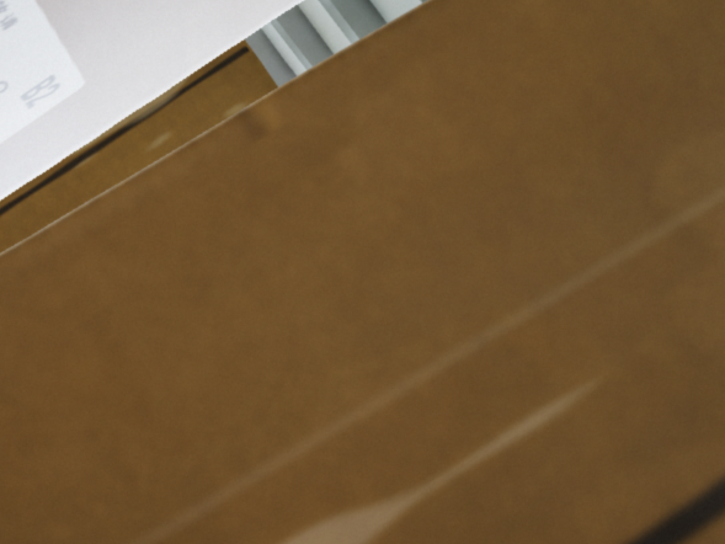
Estimate, in the real 3D scene, the distance from pixel (10, 267) to pixel (555, 511). In m, please.
roughly 0.051 m
Taking depth into account, what's the distance between pixel (369, 526) and pixel (512, 83), in m?
roughly 0.041 m
Quick sanity check: pixel (512, 83) more than 0.07 m out from the camera?
yes
Work out how far pixel (369, 526) is from the camera's viewpoint. In m, please.
roughly 0.110 m
distance from camera to pixel (555, 511), in m?
roughly 0.110 m
